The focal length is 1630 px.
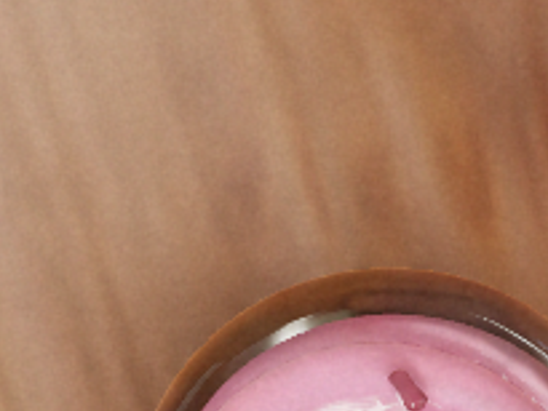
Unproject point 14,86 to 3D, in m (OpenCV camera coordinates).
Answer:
(-0.028, -0.013, 0.180)

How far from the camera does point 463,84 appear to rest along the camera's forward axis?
17.6 cm

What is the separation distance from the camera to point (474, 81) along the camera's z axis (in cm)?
17.6

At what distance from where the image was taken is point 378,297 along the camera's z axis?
15.0 centimetres

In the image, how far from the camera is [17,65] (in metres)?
0.18

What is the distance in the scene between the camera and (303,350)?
5.87 inches

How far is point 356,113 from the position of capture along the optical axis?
17.8 centimetres

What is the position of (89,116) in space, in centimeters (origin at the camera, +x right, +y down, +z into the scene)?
(-2.0, -1.0, 18.0)

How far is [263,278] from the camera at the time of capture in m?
0.18

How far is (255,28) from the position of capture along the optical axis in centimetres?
17.7

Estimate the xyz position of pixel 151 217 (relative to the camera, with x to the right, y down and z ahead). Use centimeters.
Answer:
(-1.3, 0.1, 18.1)

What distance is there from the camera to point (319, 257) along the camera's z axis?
181mm
